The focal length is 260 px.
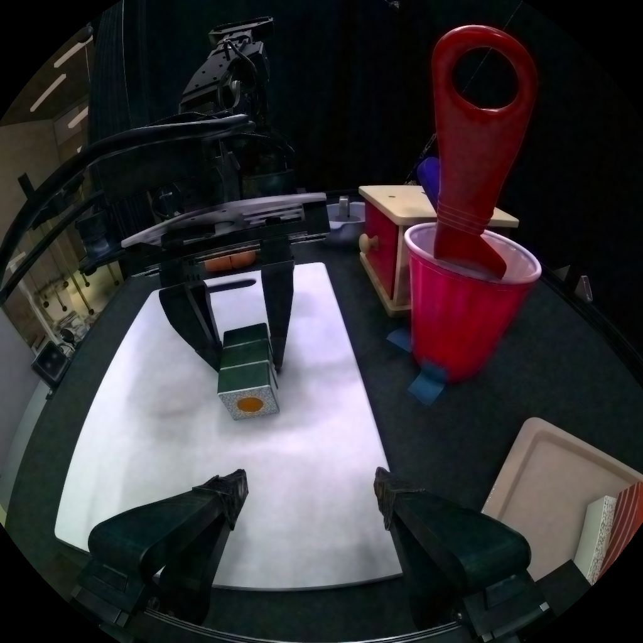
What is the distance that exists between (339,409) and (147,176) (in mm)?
180

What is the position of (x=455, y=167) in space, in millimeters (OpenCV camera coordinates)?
(41, -47, 63)

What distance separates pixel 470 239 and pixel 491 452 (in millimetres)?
151

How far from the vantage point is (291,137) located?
0.620m

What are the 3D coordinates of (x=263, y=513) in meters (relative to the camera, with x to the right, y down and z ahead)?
(-0.035, 0.117, 0.127)

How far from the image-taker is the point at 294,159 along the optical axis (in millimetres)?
659

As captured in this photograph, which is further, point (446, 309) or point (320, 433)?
point (320, 433)

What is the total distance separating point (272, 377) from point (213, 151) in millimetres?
153

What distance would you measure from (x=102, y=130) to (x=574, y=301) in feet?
3.481

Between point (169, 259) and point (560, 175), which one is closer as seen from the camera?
point (169, 259)

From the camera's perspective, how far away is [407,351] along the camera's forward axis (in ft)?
0.756

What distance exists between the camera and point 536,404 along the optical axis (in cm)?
16.4

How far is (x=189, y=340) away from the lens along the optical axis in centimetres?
16.8

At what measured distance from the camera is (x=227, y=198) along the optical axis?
13.7 cm

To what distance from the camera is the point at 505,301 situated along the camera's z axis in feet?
0.401

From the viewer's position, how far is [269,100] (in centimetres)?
58.8

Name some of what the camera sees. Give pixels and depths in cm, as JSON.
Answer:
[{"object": "red utensil", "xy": [465, 135], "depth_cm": 5.0}, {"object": "pink container", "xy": [467, 304], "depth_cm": 13.4}, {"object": "sushi slice", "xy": [246, 359], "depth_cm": 17.9}, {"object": "block", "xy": [256, 387], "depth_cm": 16.0}]

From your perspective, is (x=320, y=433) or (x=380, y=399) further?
(x=380, y=399)
